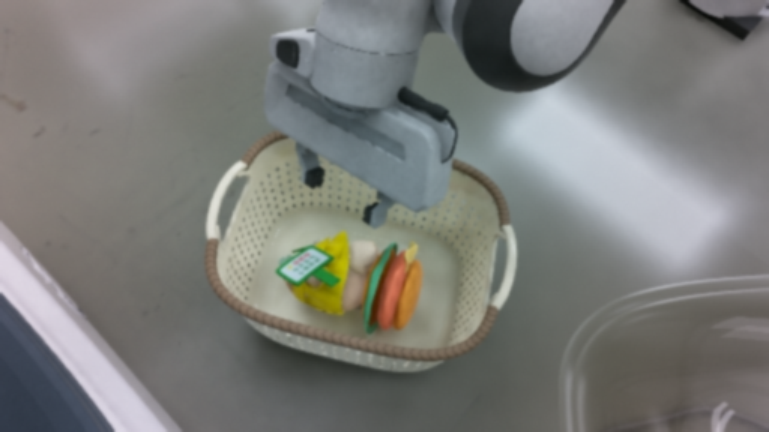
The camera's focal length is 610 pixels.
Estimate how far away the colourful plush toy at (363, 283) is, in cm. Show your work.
Real span ≈ 15.0 cm
Edge pixels: (274, 270), (420, 292)
Span in pixels = √((420 − 274)² + (292 − 270)²) = 148 px
Depth = focal length × real span ÷ span in pixels = 610 × 15.0 ÷ 148 = 61.8 cm
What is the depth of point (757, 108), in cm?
92.5
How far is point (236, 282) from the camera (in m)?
0.68
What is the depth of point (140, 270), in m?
0.74
